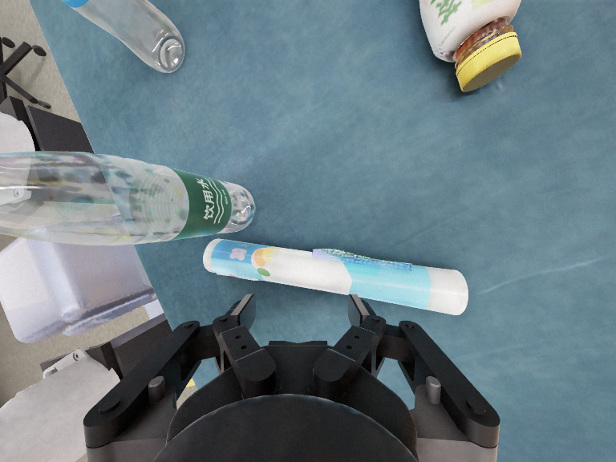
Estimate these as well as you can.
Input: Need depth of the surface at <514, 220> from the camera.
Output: Roughly 0.201 metres
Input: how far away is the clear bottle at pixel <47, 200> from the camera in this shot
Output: Roughly 0.090 metres
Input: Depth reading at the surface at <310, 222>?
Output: Roughly 0.253 metres
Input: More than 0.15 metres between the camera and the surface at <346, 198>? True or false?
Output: True
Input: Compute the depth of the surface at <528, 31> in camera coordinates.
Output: Roughly 0.185 metres
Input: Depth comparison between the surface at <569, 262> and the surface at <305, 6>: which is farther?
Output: The surface at <305, 6>
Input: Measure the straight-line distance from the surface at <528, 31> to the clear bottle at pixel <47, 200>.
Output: Roughly 0.397 metres
